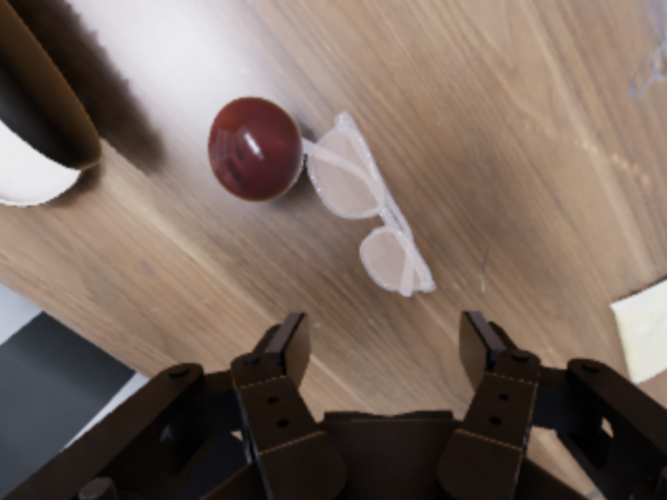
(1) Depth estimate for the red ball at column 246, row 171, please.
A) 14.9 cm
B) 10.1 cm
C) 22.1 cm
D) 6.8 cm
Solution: C)
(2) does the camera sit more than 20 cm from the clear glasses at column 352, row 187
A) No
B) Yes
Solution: B)
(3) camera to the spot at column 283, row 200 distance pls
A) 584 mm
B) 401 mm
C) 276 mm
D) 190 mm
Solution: C)
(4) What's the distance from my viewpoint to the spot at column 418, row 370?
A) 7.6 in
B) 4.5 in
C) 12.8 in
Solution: C)
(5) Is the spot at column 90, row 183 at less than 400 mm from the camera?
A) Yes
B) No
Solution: A)
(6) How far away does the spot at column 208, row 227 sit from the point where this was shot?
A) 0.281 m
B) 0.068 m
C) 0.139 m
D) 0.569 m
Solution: A)
